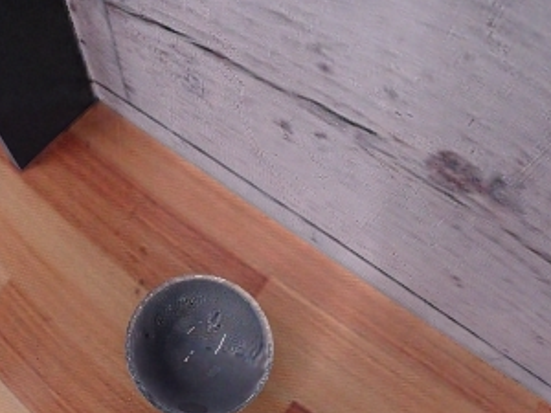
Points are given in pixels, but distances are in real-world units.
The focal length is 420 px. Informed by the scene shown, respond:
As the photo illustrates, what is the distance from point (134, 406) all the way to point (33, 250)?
68 mm

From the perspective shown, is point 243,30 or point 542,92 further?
point 243,30

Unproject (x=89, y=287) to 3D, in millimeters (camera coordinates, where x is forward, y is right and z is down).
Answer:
(137, -64, 29)

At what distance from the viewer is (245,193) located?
153mm

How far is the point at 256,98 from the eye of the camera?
0.344 ft

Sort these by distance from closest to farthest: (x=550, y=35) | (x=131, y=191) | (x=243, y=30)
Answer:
(x=550, y=35) < (x=243, y=30) < (x=131, y=191)

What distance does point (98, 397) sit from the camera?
12.1 cm

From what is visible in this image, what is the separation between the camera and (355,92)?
8.4cm

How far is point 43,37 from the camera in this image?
0.399ft

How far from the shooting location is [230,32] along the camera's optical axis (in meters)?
0.090

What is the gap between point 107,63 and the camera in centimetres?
13.8

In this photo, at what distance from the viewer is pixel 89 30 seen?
0.416ft

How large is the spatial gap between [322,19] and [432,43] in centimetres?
2.1

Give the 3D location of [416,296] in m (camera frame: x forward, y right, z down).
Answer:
(0.135, 0.047, 0.030)

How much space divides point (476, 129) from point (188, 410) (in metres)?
0.089

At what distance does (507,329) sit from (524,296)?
2.3 cm

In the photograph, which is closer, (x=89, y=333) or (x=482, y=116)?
(x=482, y=116)

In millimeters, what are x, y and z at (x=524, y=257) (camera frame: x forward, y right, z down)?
(89, 59, 13)

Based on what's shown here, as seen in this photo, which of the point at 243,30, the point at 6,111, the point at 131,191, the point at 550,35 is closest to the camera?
the point at 550,35

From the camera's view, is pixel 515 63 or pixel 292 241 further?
pixel 292 241

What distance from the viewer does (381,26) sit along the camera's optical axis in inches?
2.65

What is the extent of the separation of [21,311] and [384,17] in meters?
0.144
